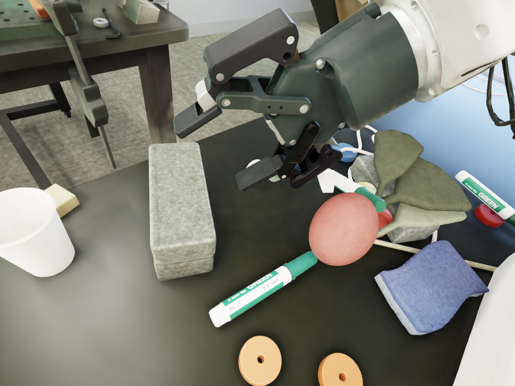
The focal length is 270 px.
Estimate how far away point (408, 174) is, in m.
0.305
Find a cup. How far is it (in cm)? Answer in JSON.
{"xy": [37, 230], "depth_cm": 19.6}
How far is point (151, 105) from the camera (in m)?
0.518
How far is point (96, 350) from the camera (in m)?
0.214
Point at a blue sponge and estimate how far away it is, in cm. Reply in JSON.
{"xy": [433, 291], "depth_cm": 27.1}
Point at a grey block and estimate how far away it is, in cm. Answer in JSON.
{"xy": [169, 165], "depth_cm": 27.1}
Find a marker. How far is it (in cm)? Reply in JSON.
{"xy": [226, 308], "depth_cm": 23.3}
